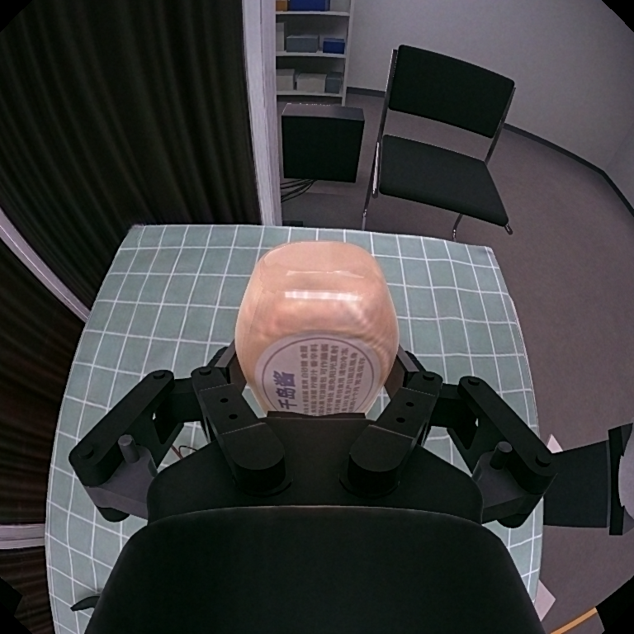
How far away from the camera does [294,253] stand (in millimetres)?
105

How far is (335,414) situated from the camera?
8.9 centimetres

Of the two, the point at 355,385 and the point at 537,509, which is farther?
the point at 537,509

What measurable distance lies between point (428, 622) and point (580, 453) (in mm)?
548

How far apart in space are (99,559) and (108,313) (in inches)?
12.39

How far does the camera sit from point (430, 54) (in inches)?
28.14

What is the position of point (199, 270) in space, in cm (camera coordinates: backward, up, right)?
(-36.8, 6.2, -15.7)

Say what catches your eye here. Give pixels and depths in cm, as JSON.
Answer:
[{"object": "beige sauce bottle", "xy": [330, 297], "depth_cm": 9.3}]

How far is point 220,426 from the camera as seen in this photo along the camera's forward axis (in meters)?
0.070

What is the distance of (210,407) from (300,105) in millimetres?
1735

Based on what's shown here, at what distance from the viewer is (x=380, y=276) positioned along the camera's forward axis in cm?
10.3

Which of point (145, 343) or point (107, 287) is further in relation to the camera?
point (107, 287)

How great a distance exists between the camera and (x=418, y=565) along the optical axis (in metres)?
0.020

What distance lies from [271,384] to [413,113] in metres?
1.269

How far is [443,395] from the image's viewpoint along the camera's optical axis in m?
0.104

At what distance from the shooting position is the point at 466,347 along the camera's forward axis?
1.071 feet

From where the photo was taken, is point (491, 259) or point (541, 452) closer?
point (541, 452)

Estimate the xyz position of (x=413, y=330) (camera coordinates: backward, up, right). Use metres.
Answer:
(-0.337, -0.016, 0.114)
